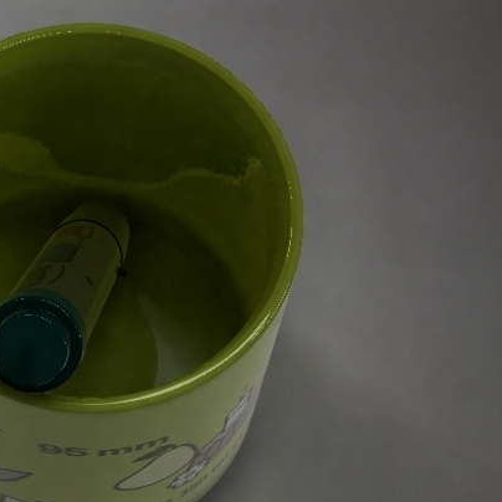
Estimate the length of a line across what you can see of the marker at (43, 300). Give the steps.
Actual size ~ 1.8 cm
Opposite edges: (15, 286), (94, 326)
Apparent size = sqrt((94 - 15)**2 + (326 - 286)**2) = 89 px
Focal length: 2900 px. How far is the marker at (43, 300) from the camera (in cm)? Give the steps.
Depth = focal length * actual size / apparent size = 2900 * 1.8 / 89 = 58.7 cm
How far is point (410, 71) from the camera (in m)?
0.695
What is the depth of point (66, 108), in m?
0.628
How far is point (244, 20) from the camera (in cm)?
70.1
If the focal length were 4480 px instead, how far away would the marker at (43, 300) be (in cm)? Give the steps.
Depth = focal length * actual size / apparent size = 4480 * 1.8 / 89 = 90.6 cm
